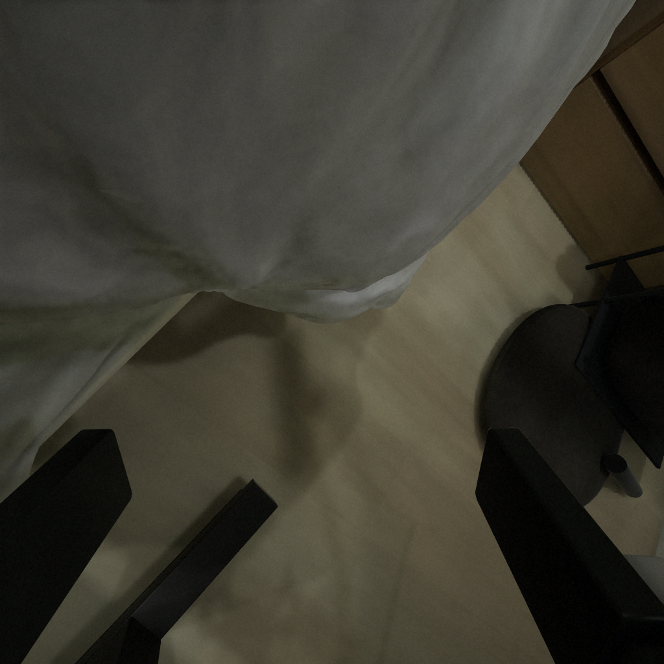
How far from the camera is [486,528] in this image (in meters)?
0.919

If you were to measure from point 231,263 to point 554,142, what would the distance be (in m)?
1.363

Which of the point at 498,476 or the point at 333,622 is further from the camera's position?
the point at 333,622

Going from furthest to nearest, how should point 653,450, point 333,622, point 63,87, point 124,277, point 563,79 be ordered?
point 653,450 → point 333,622 → point 563,79 → point 124,277 → point 63,87

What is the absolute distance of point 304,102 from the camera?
0.044m

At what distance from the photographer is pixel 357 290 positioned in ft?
0.732

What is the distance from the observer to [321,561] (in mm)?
719

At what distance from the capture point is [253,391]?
0.698 m

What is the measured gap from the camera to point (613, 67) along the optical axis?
2.766ft

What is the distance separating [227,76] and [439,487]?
99.7 cm

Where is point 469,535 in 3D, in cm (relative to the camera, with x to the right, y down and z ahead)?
(38.4, 56.9, 89.2)

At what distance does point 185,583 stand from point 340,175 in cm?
69.7

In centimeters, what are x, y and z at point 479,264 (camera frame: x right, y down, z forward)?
(47.2, -21.5, 102.1)

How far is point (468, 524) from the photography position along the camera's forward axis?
2.937ft

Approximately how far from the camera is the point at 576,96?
92.8cm

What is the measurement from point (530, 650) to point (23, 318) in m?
1.435

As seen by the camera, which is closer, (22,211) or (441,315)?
(22,211)
